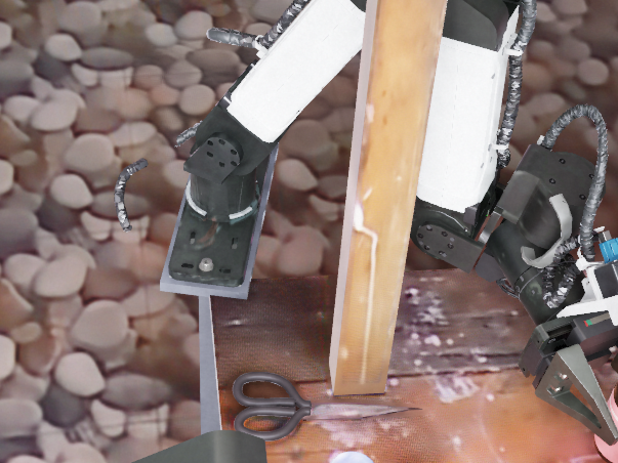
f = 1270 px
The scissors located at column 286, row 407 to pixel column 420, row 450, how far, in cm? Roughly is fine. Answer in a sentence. From the scissors located at column 286, row 407 to pixel column 420, row 450 it is 12 centimeters.
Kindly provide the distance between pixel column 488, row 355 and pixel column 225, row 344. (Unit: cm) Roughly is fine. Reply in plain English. Straight-line distance, pixel column 488, row 355 to pixel column 225, row 344: 23 centimeters.
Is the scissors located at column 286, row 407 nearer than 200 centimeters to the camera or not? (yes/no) yes
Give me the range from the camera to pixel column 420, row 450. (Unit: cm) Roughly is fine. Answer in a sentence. The distance between the lens and pixel column 420, row 450 is 105 centimeters.
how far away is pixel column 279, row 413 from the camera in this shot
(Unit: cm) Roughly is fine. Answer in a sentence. The distance from the camera to pixel column 279, row 413 is 106 centimeters.
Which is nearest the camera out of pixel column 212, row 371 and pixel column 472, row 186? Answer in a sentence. The nearer to the camera, of pixel column 212, row 371 and pixel column 472, row 186, is pixel column 472, row 186.
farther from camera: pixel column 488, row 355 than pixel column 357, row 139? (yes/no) yes
